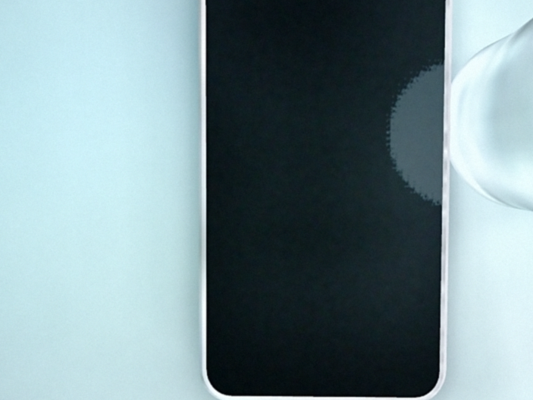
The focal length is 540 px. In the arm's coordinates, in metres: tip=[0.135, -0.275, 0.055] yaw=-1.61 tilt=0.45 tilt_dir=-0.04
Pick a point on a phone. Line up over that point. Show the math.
Phone: pixel (338, 49)
Going straight down, the gripper lands at: (313, 335)
Offset right in the image ≈ 0.007 m
Offset up in the image ≈ 0.086 m
Image right, in the arm's axes = (cos(yaw), sin(yaw)) = (cos(-1.61), sin(-1.61)) = (-0.039, -0.999)
Image up, in the arm's axes = (-sin(yaw), cos(yaw)) = (0.999, -0.039)
Move = offset right × image right + offset up × image up = 0.007 × (-0.039, -0.999) + 0.086 × (0.999, -0.039) = (0.086, -0.010) m
Target = tip + move = (0.135, -0.275) + (0.086, -0.010) = (0.221, -0.285) m
Length of the move = √(0.086² + (-0.010)²) = 0.087 m
Lined up already (within 0.02 m)? 0.087 ≥ 0.02, so no
